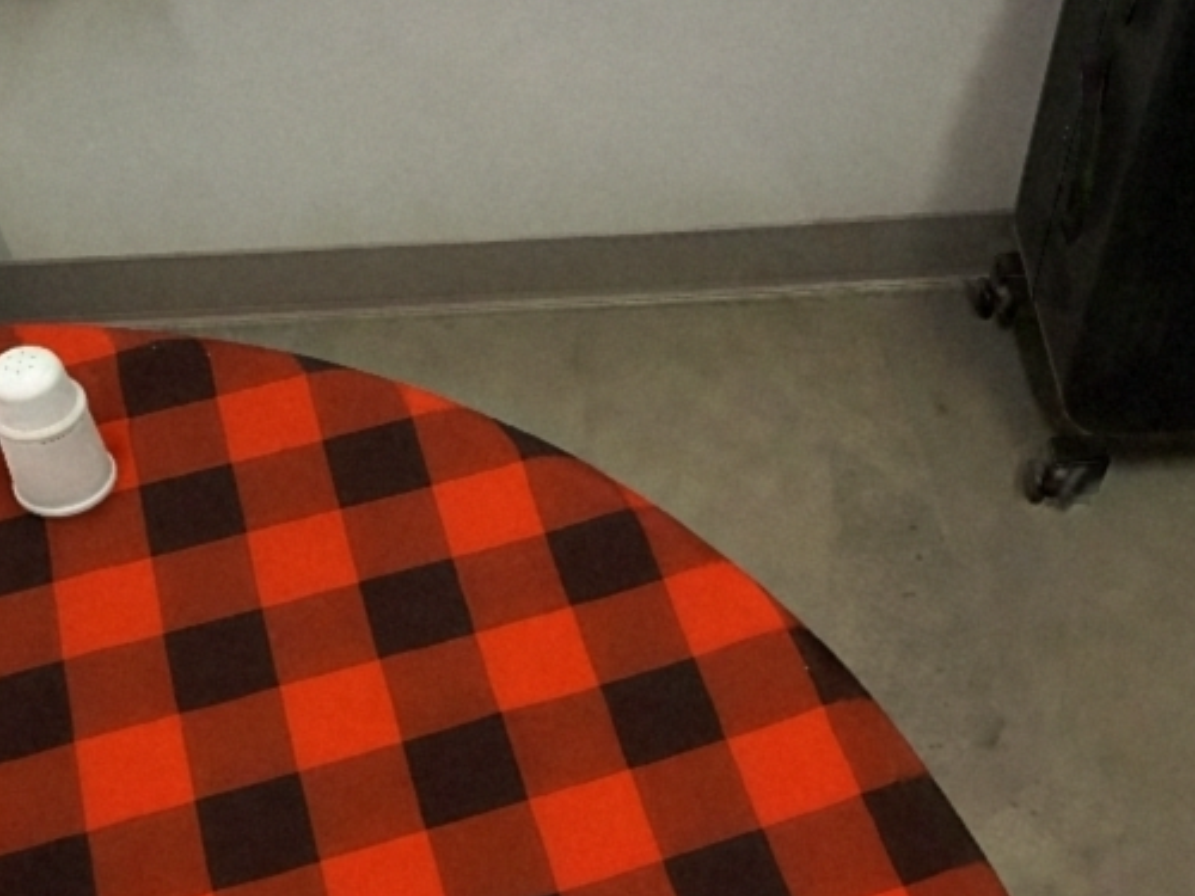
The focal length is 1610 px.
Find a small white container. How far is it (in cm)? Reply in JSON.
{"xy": [65, 459], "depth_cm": 67.1}
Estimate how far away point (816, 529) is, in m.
1.620
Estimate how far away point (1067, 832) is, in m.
1.439
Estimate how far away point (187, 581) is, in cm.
67.6
